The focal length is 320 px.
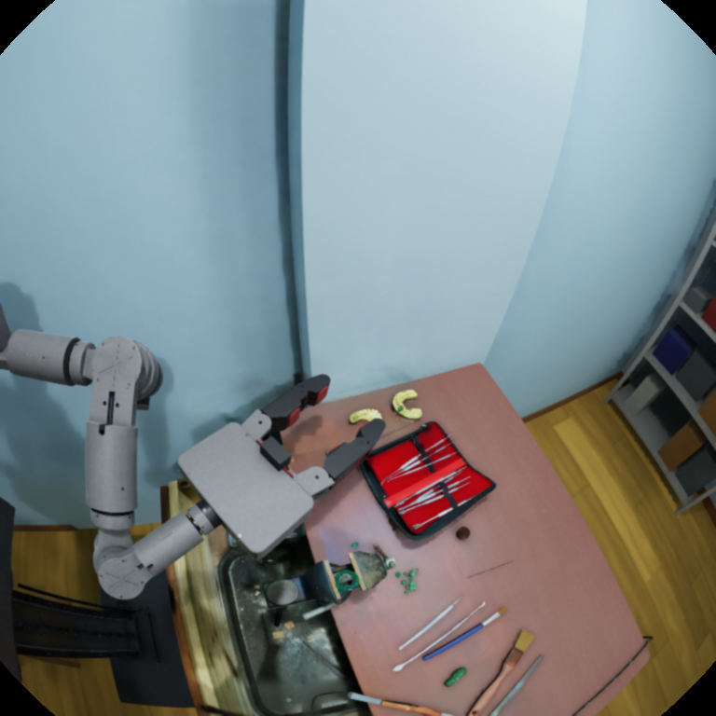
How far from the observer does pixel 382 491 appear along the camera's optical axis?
21.83 inches

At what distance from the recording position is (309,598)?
1.176ft

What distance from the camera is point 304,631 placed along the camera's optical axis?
49.9 centimetres

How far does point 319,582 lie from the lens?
363mm

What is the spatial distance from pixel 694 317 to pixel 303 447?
81.18 inches

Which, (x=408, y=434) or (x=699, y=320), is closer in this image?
(x=408, y=434)

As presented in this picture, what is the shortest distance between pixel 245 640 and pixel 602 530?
5.811 ft

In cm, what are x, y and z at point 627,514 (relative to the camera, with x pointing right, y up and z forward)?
(158.0, -91.4, 126.5)

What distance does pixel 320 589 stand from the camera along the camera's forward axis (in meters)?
0.36

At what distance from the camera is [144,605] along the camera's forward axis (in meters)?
0.65

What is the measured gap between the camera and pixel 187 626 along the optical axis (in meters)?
0.38

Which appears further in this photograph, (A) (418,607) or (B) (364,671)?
(A) (418,607)

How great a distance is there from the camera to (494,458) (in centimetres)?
61.9

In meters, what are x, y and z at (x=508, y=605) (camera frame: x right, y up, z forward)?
(0.263, -0.432, 0.404)

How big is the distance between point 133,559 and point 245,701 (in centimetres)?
46.9

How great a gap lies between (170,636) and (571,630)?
3.485ft

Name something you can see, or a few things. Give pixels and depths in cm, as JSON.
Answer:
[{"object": "wooden handled brush", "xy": [522, 639], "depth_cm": 34.9}, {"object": "black bench vice", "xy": [297, 586], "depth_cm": 37.3}, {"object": "wax knife", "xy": [411, 707], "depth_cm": 27.9}, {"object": "red zippered tool case", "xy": [384, 467], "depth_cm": 59.6}]

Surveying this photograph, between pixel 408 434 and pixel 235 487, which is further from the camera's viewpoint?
pixel 408 434
